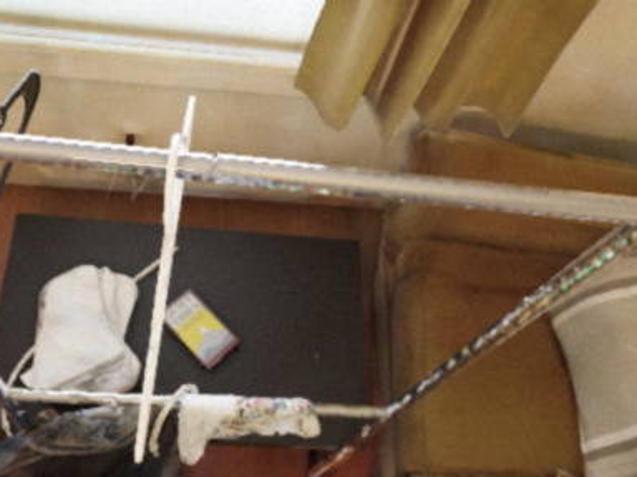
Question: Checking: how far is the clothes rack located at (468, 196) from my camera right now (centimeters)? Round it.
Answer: 60 cm

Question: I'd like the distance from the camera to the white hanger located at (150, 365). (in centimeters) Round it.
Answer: 64 cm

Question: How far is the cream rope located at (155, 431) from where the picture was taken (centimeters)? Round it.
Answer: 126 cm

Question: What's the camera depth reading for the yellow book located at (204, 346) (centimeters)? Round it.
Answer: 169 cm

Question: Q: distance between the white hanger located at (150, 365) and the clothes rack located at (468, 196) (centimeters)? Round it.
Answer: 32 cm

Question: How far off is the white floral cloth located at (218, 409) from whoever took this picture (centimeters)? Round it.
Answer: 124 cm

